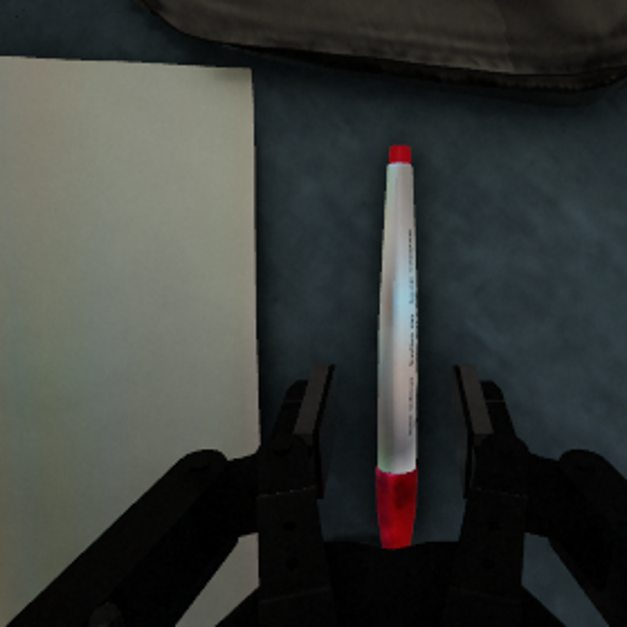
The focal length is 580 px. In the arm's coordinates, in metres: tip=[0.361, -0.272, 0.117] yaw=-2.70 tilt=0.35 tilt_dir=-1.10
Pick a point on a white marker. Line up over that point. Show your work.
White marker: at (398, 333)
Going straight down, the gripper lands at: (395, 385)
Error right in the image: about 0.001 m
Error up in the image: about 0.017 m
Image right, in the arm's axes = (cos(yaw), sin(yaw)) = (cos(-2.70), sin(-2.70)) = (-0.904, -0.427)
Image up, in the arm's axes = (-sin(yaw), cos(yaw)) = (0.427, -0.904)
Move = error right * image right + error up * image up = 0.001 * (-0.904, -0.427) + 0.017 * (0.427, -0.904) = (0.006, -0.016) m
New position = tip + move = (0.361, -0.272) + (0.006, -0.016) = (0.367, -0.288) m
Distance to move = sqrt(0.006^2 + (-0.016)^2) = 0.017 m
Lined up to begin with (within 0.02 m)? 0.017 < 0.02, so yes
